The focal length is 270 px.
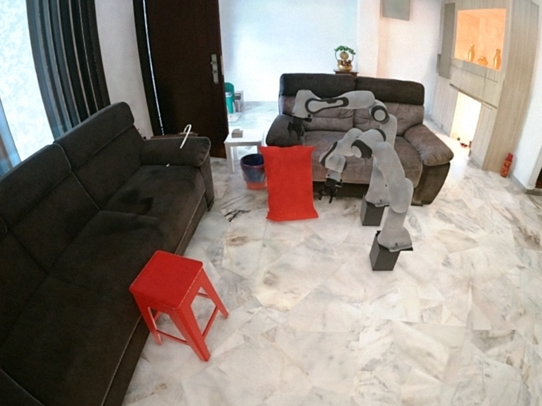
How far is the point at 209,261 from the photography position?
168.4 cm

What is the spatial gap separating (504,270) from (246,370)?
188.6 centimetres

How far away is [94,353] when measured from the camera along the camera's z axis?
0.741 metres

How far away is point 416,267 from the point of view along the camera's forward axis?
154.8 centimetres

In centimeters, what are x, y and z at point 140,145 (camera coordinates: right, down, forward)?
(-103.5, -46.0, 191.5)

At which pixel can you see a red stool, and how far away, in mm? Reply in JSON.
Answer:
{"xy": [175, 279], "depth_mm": 992}

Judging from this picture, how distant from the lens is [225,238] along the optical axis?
73.26 inches

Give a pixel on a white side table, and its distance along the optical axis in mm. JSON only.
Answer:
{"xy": [250, 134], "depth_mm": 2567}

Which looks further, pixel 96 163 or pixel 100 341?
pixel 96 163

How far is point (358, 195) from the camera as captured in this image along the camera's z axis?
6.892ft

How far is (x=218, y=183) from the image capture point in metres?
2.481

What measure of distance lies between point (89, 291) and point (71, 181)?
0.727 m

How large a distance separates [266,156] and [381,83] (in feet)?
4.284

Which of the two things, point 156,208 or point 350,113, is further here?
point 350,113

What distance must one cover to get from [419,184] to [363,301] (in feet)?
3.723

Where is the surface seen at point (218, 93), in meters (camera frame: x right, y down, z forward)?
(-0.524, -1.092, 2.471)

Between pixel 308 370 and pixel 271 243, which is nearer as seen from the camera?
pixel 308 370

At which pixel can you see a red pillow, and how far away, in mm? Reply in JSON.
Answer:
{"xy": [289, 201], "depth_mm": 1897}

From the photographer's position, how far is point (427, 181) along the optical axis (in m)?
1.917

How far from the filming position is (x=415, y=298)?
4.441 feet
